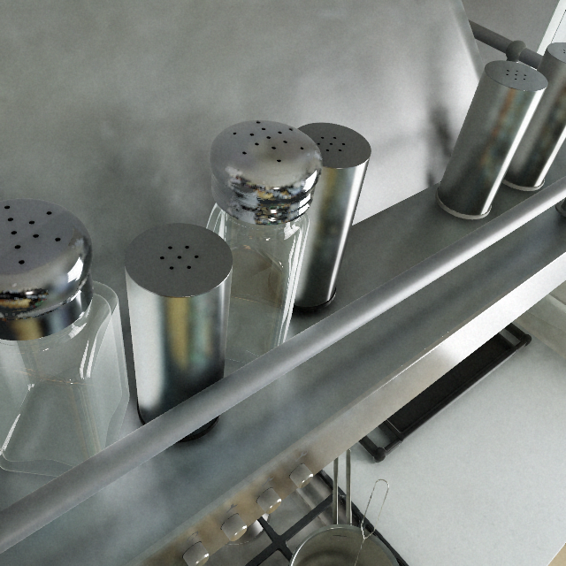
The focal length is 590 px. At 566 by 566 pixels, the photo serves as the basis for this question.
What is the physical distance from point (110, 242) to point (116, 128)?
0.147 ft

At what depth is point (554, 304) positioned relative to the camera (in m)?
1.31

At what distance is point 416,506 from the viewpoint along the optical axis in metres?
1.06

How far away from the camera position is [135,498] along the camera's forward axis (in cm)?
20.2

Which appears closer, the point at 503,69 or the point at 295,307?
the point at 295,307

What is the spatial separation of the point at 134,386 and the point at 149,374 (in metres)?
0.05

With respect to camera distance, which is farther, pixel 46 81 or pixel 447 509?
pixel 447 509

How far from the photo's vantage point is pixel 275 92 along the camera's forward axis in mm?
271

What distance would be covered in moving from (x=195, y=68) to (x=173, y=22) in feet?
0.06

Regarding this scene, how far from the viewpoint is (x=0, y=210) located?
0.503 feet

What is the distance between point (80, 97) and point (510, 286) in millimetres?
221

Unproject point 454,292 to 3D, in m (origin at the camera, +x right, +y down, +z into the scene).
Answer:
(0.086, 0.005, 0.293)

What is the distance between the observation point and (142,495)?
0.666ft

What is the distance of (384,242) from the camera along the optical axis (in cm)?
31.3

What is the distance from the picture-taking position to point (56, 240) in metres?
0.15

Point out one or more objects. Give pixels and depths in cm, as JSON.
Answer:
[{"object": "steel shaker", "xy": [495, 101], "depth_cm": 28.8}, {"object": "range hood control", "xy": [234, 533], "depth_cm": 21.8}]

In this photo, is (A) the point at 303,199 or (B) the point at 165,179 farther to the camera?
(B) the point at 165,179

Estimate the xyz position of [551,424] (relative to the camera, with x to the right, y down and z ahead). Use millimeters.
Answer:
(557, 295, 1216)
